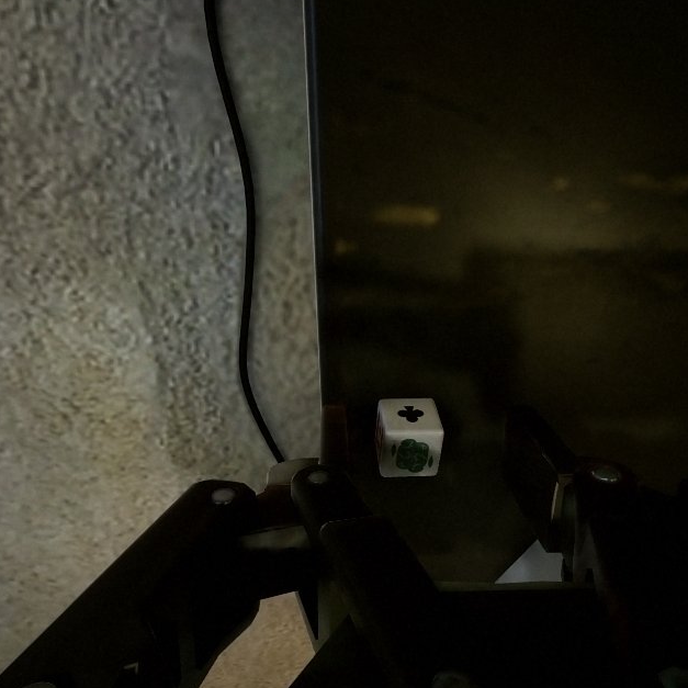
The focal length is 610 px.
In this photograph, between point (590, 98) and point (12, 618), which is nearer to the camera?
point (590, 98)

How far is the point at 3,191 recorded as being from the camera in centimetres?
53.2

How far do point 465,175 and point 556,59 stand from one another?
30 millimetres

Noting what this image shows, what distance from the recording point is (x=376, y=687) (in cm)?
7.7

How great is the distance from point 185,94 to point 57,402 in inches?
13.70

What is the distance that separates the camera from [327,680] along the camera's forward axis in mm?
77

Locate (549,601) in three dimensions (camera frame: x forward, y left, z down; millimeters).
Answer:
(92, -31, 39)

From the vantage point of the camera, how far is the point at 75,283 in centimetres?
57.9

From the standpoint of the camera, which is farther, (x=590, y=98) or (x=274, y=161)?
(x=274, y=161)

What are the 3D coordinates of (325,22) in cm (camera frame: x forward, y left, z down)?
(12.3, 0.4, -6.5)

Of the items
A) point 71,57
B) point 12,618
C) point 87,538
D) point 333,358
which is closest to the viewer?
point 333,358

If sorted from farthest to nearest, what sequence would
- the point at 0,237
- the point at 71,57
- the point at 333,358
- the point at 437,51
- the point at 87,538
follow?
the point at 87,538 > the point at 0,237 > the point at 71,57 > the point at 333,358 > the point at 437,51

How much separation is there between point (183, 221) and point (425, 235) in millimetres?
448

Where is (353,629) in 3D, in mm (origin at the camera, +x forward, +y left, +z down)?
(88, -1, 41)

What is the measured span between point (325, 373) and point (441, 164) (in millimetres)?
63

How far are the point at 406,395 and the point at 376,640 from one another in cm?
10.1

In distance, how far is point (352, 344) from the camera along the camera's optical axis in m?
0.163

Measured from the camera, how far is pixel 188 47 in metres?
0.485

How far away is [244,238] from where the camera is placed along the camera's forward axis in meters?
0.568

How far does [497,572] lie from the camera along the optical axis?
21.4 centimetres

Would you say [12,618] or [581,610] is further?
[12,618]

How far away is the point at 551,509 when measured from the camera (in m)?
0.133

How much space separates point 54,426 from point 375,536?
65.2 cm
